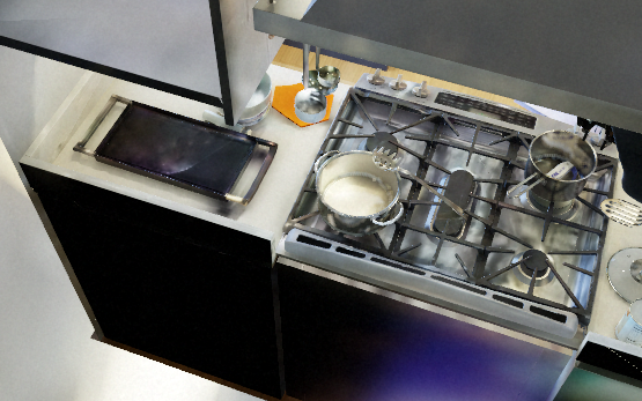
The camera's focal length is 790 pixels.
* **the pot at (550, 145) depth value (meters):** 2.09
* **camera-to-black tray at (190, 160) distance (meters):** 2.14
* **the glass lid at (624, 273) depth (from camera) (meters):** 1.94
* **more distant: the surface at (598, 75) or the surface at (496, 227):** surface at (496, 227)
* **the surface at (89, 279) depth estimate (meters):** 2.47
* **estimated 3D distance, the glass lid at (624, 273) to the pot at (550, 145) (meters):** 0.39
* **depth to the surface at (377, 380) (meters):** 2.36
